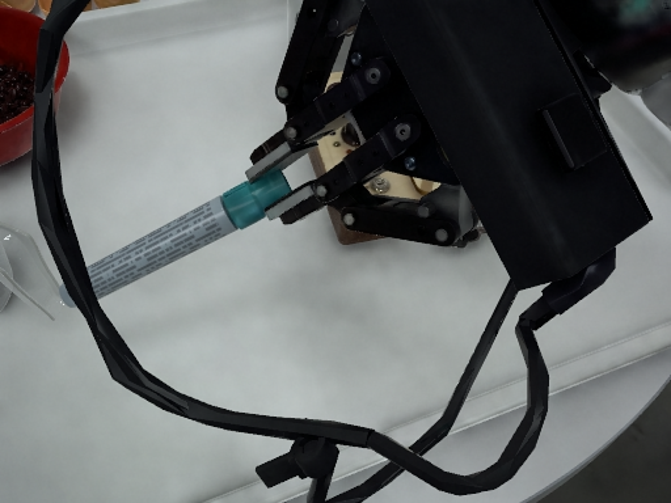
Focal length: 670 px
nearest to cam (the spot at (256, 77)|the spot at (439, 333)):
The spot at (439, 333).
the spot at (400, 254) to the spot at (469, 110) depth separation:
0.303 meters.
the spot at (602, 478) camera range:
1.131 meters.
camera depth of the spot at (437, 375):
0.416 meters.
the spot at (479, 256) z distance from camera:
0.473 meters.
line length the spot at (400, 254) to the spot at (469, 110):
0.306 meters.
